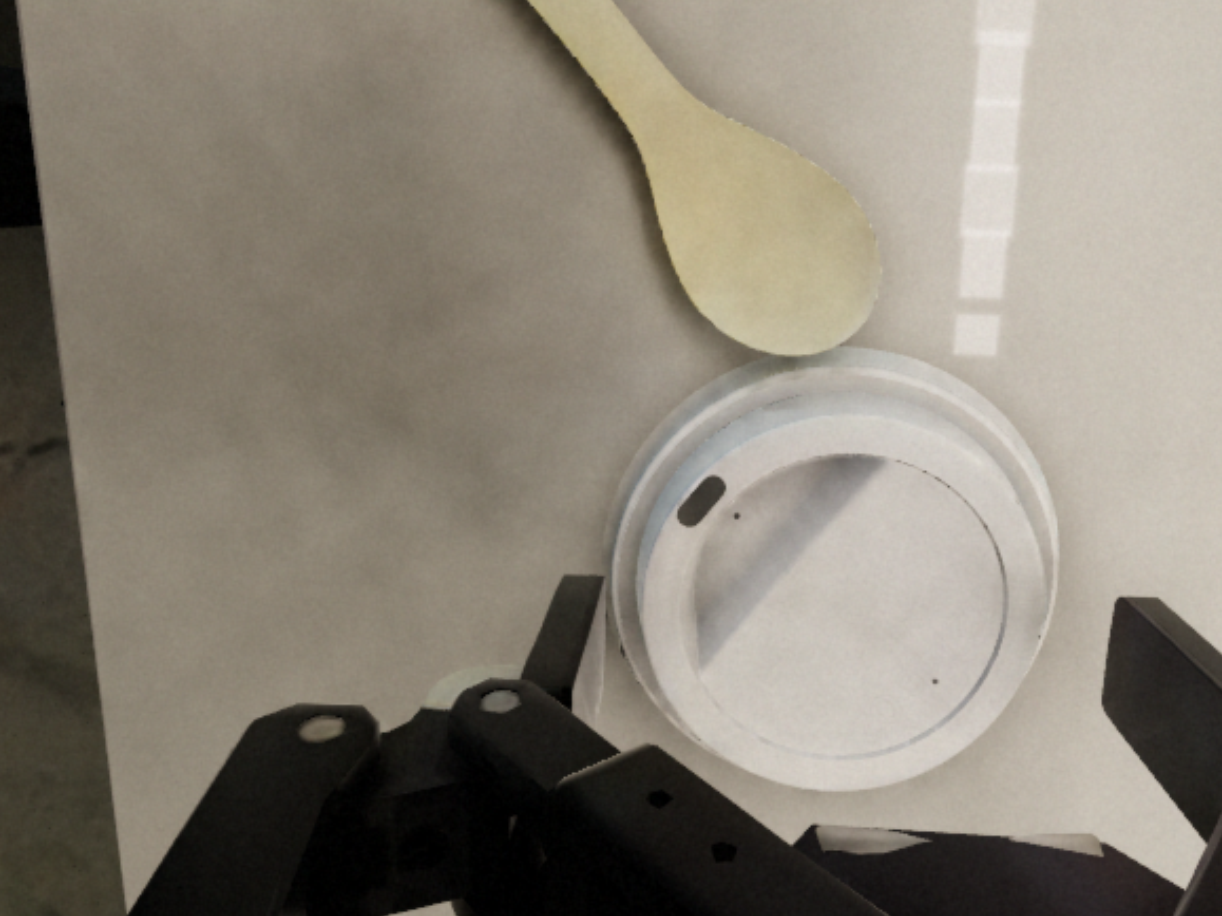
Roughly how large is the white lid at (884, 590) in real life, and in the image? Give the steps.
Physical span ≈ 8.5 cm
Edge pixels: (631, 463), (1031, 664)
Span in the image = √((1031 − 631)² + (664 − 463)²) = 448 px
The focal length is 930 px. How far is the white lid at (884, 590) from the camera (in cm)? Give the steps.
Depth = focal length × physical span ÷ span in the image = 930 × 8.5 ÷ 448 = 17.6 cm
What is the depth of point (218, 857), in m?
0.081
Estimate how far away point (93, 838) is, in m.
1.181
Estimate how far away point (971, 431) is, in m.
0.177
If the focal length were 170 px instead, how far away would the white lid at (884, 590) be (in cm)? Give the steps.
Depth = focal length × physical span ÷ span in the image = 170 × 8.5 ÷ 448 = 3.2 cm
